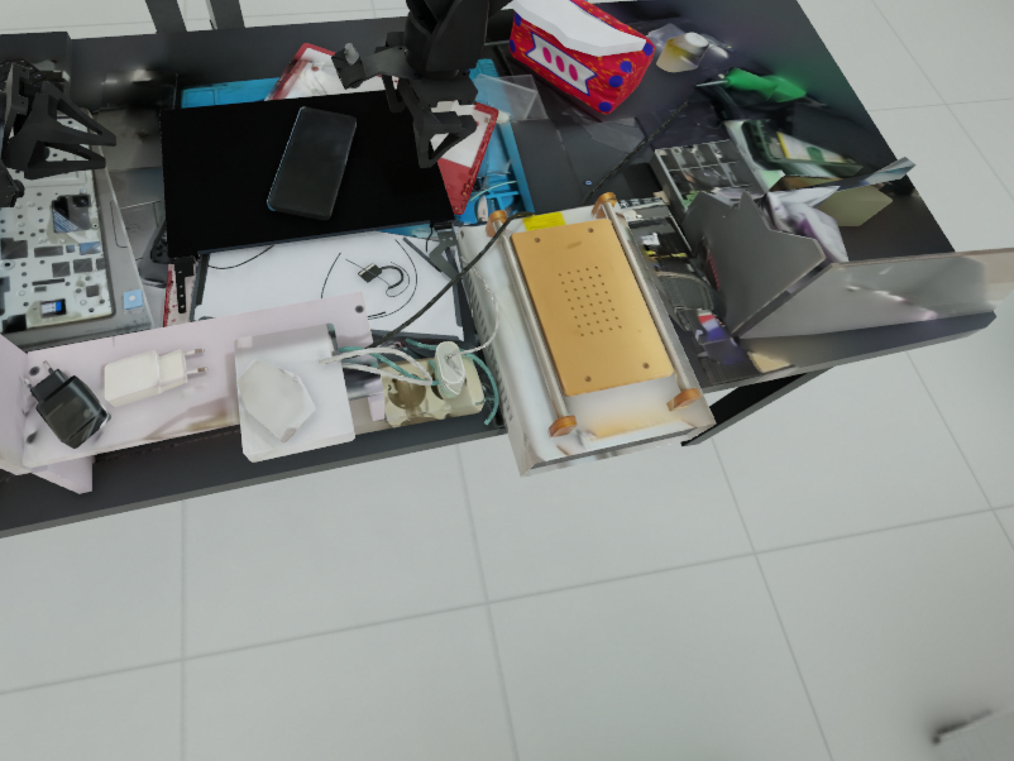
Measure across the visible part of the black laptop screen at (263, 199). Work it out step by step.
Actual span: about 33.5 cm
Edge pixels: (165, 212), (442, 177)
Span in the image = sqrt((442 - 165)^2 + (212 - 177)^2) = 279 px
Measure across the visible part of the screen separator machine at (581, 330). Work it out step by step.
Actual span: about 28.2 cm
Edge pixels: (546, 211), (619, 454)
Span in the image = sqrt((619 - 546)^2 + (454 - 211)^2) = 254 px
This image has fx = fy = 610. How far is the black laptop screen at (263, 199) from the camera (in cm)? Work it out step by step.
Depth = focal length * actual span / span in the image = 610 * 33.5 / 279 = 73.2 cm
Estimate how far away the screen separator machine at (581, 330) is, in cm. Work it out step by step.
Depth = focal length * actual span / span in the image = 610 * 28.2 / 254 = 67.7 cm
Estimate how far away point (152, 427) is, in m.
0.537
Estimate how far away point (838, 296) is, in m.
0.646
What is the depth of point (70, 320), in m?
0.653
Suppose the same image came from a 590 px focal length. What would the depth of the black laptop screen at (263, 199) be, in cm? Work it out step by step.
Depth = focal length * actual span / span in the image = 590 * 33.5 / 279 = 70.8 cm
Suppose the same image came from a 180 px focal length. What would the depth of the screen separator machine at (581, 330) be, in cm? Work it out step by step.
Depth = focal length * actual span / span in the image = 180 * 28.2 / 254 = 20.0 cm
